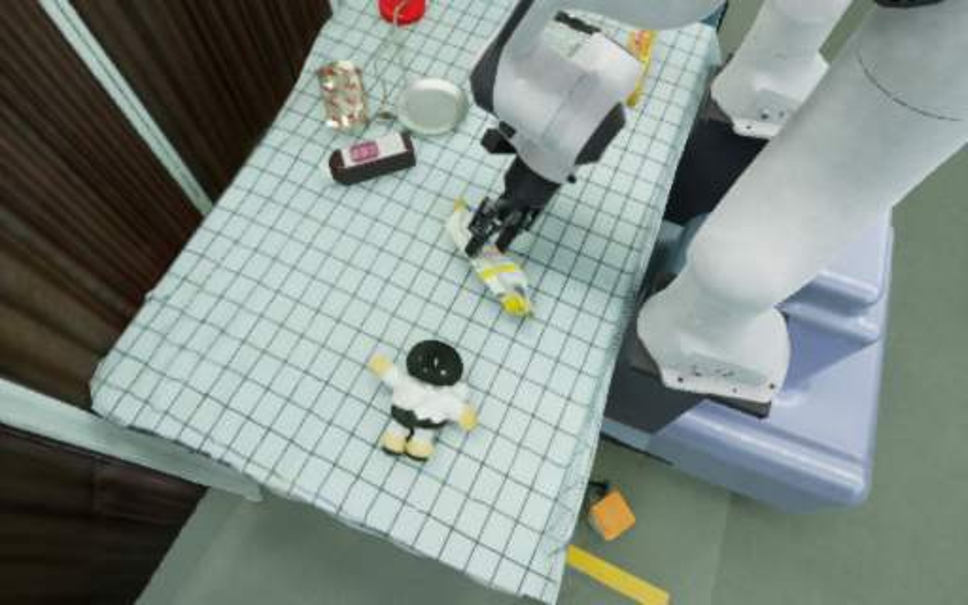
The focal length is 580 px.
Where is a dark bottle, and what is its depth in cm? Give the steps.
Location: (396, 155)
Edges: (330, 171), (413, 147)
Apparent span = sqrt((413 - 330)**2 + (171 - 147)**2) = 86 px
Physical span ~ 14.3 cm
Depth = focal length * physical span / apparent span = 580 * 14.3 / 86 = 96.4 cm
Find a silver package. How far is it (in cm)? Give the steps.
Location: (346, 97)
Edges: (323, 101), (366, 93)
Apparent span = sqrt((366 - 323)**2 + (101 - 93)**2) = 44 px
Physical span ~ 7.8 cm
Depth = focal length * physical span / apparent span = 580 * 7.8 / 44 = 102.8 cm
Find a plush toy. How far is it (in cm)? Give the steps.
Location: (424, 409)
Edges: (391, 409), (468, 388)
Apparent span = sqrt((468 - 391)**2 + (409 - 388)**2) = 80 px
Physical span ~ 11.1 cm
Depth = focal length * physical span / apparent span = 580 * 11.1 / 80 = 80.5 cm
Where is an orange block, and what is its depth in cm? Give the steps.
Location: (617, 518)
Edges: (595, 490), (621, 531)
Apparent span = sqrt((621 - 595)**2 + (531 - 490)**2) = 49 px
Physical span ~ 11.4 cm
Depth = focal length * physical span / apparent span = 580 * 11.4 / 49 = 134.9 cm
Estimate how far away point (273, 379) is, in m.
0.86
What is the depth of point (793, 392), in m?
1.22
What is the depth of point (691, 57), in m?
1.13
